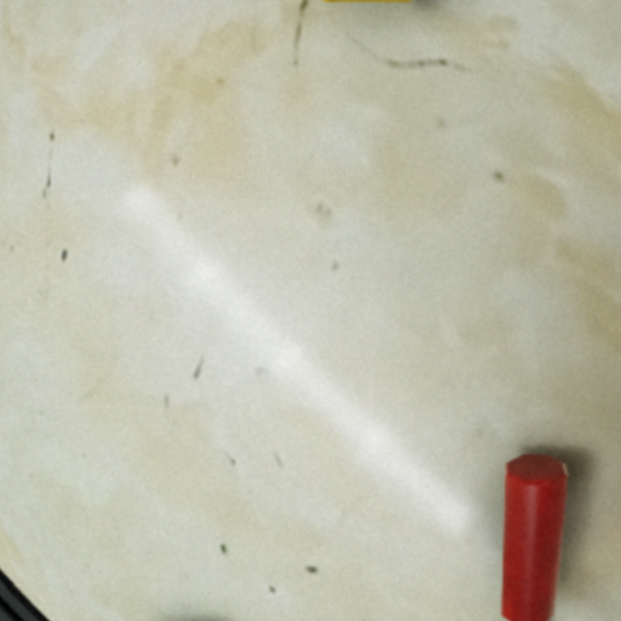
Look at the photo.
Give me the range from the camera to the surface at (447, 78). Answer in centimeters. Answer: 10.2 cm
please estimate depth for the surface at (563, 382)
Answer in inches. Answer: 4.1 in
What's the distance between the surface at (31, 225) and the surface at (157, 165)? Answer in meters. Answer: 0.047 m
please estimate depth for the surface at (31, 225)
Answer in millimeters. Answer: 144 mm
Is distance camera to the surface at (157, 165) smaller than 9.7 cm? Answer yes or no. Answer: no
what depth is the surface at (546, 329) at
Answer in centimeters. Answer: 10.4 cm
